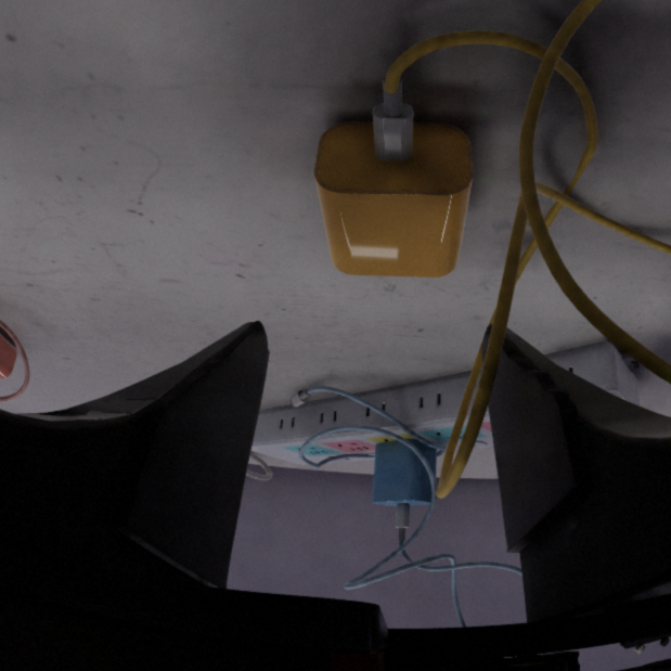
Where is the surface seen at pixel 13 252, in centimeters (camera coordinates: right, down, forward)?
(-16.1, -3.9, 23.4)

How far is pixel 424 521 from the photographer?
0.336 metres

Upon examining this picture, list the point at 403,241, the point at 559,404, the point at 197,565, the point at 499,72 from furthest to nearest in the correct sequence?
the point at 403,241 > the point at 499,72 > the point at 197,565 > the point at 559,404

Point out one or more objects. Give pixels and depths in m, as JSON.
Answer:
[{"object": "blue cable", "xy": [427, 568], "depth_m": 0.308}, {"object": "yellow plug", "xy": [409, 173], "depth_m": 0.135}]

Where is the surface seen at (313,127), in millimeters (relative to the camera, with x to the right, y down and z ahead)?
(-7, -61, 150)

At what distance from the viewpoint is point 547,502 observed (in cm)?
8.8

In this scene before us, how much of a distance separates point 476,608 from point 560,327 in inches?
20.66

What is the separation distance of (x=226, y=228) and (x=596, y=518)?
170 millimetres

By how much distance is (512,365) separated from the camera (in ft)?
0.371

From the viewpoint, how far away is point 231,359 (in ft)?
0.398

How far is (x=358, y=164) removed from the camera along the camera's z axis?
0.454 feet

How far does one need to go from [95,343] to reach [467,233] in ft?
0.847

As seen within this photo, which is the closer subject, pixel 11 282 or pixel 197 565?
pixel 197 565

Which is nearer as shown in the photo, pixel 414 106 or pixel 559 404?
pixel 559 404

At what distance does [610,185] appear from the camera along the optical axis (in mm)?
156

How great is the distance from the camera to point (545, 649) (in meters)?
0.065

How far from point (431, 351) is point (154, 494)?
229 millimetres

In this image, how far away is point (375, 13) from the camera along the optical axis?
0.367 ft
